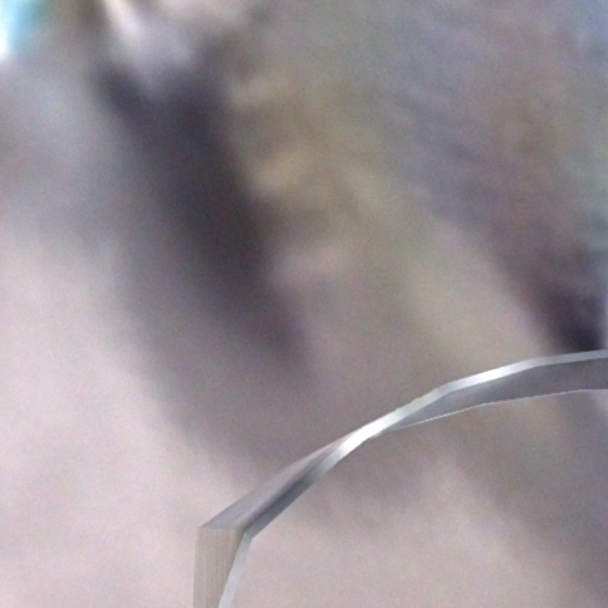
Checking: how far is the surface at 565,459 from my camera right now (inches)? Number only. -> 7.8
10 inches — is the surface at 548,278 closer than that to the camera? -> Yes
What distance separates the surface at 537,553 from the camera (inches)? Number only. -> 7.8
